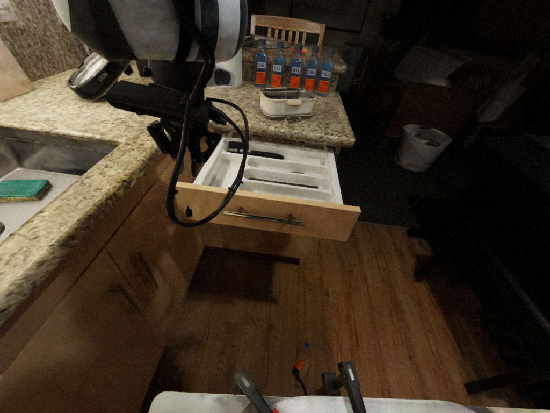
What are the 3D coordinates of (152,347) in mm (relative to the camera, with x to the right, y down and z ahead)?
(-436, 501, 813)

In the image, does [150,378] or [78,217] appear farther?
[150,378]

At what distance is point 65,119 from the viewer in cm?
65.9

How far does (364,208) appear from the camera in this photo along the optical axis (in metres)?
1.820

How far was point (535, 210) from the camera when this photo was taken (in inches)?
33.64

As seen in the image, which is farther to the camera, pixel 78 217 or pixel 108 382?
pixel 108 382

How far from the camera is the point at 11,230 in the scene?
54.5cm

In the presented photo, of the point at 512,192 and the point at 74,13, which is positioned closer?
the point at 74,13

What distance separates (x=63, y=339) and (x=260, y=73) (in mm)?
1070

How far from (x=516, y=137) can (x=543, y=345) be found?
36.80 inches

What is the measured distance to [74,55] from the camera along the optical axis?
0.980 meters

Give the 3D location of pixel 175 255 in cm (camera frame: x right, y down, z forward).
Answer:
(-38.9, 19.1, 89.7)

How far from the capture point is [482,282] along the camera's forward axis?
1.307 meters

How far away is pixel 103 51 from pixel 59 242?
12.72 inches

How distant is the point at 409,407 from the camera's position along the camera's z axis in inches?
13.58

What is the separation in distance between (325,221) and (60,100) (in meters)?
0.931

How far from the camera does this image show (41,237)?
1.224 ft
